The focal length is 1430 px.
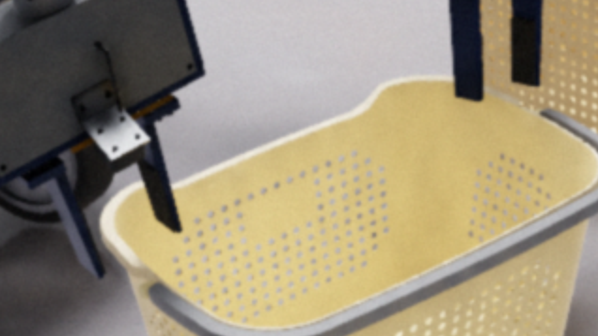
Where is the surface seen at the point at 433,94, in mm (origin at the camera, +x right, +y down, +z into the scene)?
(106, -57, 1131)

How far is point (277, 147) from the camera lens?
1082 millimetres

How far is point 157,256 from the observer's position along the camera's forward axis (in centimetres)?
103.8

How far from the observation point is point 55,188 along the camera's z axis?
34.68 inches

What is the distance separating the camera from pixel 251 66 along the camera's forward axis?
61.87 inches

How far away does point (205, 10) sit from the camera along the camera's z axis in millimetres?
1707

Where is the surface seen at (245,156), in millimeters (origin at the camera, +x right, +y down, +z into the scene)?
(-40, -8, 1071)

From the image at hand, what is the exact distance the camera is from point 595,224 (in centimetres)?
126.3

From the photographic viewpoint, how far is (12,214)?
4.378ft

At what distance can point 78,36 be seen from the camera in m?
0.83

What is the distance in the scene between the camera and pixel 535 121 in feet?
3.51
